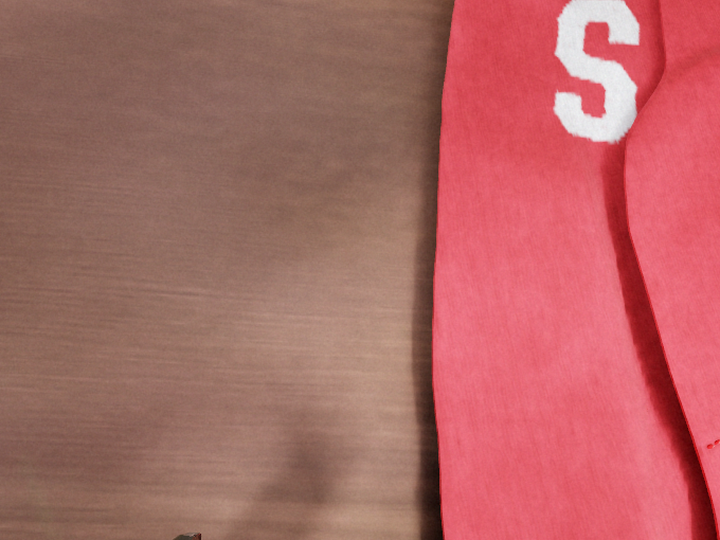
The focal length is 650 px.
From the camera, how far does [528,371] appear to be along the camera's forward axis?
0.477 feet

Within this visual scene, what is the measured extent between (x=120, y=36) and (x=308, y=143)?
0.193ft

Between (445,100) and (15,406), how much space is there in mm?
126

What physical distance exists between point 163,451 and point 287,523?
1.19 inches

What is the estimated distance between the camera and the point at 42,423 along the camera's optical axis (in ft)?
0.447

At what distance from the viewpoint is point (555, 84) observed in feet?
0.598

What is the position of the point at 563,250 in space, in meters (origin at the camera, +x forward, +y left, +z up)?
(0.156, -0.050, 0.005)

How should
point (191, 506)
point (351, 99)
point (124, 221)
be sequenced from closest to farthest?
point (191, 506), point (124, 221), point (351, 99)

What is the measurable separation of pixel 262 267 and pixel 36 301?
5.0 cm

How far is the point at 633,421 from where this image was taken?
0.140 meters

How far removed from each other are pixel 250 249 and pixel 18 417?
2.40 inches

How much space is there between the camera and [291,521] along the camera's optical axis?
134 mm

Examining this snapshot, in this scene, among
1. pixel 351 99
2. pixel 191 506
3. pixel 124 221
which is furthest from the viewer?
pixel 351 99

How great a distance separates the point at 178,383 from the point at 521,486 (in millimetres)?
77

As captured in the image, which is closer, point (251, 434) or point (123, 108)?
point (251, 434)

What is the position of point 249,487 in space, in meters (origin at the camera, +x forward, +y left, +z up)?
(0.136, 0.023, -0.046)

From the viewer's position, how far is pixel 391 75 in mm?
186

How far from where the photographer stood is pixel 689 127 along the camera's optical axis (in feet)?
0.577

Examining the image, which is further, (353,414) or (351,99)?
(351,99)

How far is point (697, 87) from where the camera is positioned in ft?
0.592

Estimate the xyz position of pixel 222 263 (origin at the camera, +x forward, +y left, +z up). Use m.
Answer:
(0.156, 0.033, 0.001)

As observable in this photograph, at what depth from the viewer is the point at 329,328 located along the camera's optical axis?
0.153 metres
